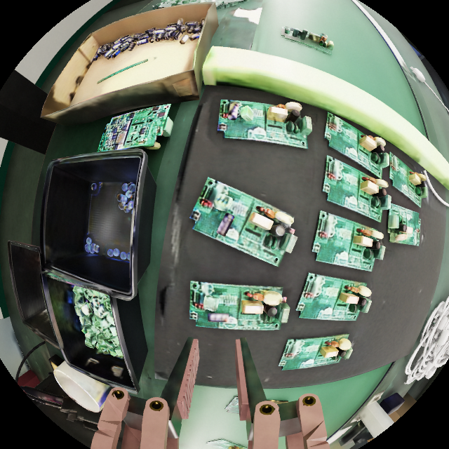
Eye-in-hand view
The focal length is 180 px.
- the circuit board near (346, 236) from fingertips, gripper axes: right by 12.5 cm, then up by 7.7 cm, then forward by 4.2 cm
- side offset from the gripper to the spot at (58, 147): left by 22.9 cm
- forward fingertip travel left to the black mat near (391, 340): 4.2 cm
